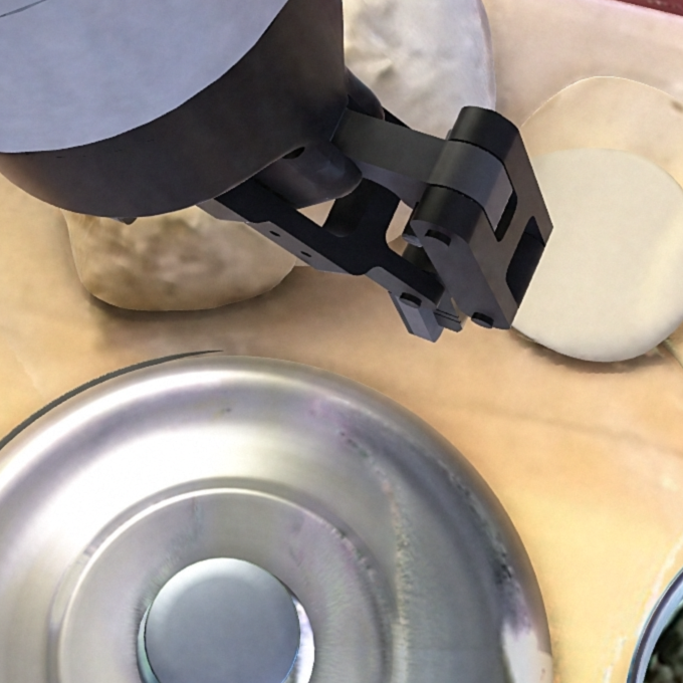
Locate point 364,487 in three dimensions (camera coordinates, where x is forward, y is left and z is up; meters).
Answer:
(0.557, -0.008, -0.052)

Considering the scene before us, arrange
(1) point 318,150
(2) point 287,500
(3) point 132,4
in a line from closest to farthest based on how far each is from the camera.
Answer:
1. (3) point 132,4
2. (1) point 318,150
3. (2) point 287,500

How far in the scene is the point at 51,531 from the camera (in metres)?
0.55

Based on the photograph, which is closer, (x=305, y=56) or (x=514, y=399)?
(x=305, y=56)

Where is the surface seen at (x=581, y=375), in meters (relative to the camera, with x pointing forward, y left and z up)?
(0.601, -0.093, -0.013)

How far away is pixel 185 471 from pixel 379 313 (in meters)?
0.11

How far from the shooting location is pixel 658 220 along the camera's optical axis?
0.62 metres

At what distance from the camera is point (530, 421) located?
59.4 centimetres

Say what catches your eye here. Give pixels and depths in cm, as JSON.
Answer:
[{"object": "dough wrapper", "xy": [645, 131], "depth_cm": 63.7}, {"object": "pot lid", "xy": [277, 615], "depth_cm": 49.4}]

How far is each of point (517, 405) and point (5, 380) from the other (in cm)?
19.7

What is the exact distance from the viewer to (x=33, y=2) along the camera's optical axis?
19.3 centimetres

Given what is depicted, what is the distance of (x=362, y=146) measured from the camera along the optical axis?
0.29 m

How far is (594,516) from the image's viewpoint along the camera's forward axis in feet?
1.91

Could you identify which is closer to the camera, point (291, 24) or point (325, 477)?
point (291, 24)

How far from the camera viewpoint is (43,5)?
0.637ft

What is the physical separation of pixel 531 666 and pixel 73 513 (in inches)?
6.66

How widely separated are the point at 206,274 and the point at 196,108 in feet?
1.14

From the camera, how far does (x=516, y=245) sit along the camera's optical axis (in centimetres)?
31.3
